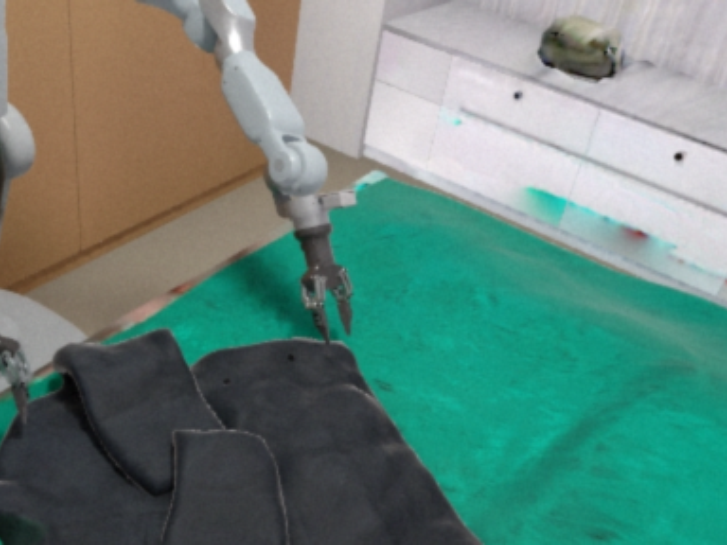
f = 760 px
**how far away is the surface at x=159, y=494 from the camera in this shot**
Around 1.04 m

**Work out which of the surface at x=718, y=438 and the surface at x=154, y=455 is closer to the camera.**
The surface at x=154, y=455

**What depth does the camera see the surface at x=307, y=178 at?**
Around 1.27 m

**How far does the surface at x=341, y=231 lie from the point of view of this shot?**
Around 1.72 m

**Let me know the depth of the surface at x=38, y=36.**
Around 1.85 m

